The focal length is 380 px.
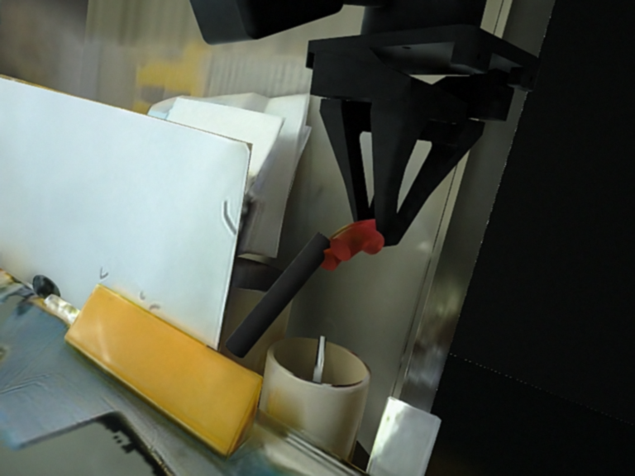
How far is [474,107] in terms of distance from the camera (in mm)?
185

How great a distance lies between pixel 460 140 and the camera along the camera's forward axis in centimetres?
19.3

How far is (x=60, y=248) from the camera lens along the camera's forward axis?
36.5 cm

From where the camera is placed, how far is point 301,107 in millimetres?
382

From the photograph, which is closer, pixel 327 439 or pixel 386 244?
pixel 386 244

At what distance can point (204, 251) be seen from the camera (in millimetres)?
274

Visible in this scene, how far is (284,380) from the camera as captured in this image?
285mm

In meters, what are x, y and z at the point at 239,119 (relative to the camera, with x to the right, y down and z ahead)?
(-0.073, -0.111, 0.359)

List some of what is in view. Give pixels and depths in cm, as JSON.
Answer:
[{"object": "silver pen", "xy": [319, 366], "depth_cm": 33.8}, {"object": "white board", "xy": [95, 167], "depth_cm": 33.2}, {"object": "yellow block", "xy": [111, 328], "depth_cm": 30.6}]

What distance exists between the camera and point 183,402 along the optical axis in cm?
25.7

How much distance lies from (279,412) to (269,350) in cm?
4.8

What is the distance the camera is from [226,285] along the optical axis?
266 millimetres

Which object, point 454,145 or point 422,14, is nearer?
point 422,14

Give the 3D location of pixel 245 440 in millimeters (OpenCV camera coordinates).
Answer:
(-48, 134, 252)

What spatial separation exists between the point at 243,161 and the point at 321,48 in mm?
88

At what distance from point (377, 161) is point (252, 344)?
10.8 centimetres

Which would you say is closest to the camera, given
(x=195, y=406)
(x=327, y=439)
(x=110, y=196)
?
(x=195, y=406)

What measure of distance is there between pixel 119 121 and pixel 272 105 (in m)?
0.148
